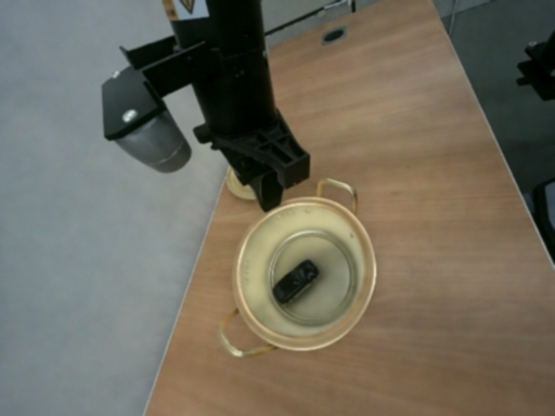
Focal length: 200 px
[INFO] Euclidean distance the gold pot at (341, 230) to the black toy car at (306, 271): 7.2cm
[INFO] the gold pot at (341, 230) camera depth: 25.4cm
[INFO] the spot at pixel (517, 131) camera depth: 84.8cm
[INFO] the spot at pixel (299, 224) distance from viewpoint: 29.6cm
